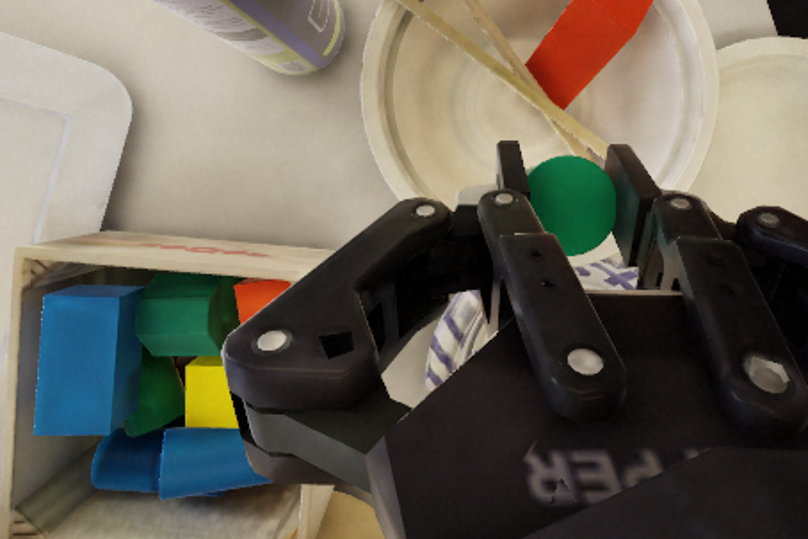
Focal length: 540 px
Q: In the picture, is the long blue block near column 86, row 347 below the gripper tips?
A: Yes.
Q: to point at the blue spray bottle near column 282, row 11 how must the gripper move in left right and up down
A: Go 3.8 inches to the left and 1.5 inches up.
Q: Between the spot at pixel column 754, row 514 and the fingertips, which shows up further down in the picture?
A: The spot at pixel column 754, row 514 is further down in the picture.
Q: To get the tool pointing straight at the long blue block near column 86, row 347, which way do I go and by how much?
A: Correction is 7.5 inches to the left and 3.6 inches down.
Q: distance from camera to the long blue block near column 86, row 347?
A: It's 9.0 inches away.
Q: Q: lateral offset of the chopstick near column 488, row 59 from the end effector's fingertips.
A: Looks like 0.8 inches to the left.
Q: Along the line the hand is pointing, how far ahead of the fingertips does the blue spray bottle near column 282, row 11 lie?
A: 1.9 inches or so.
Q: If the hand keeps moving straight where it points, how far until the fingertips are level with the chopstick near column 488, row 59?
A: 3.4 inches from the fingertips.
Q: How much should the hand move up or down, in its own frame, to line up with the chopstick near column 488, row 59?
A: Roughly 0.5 inches up.
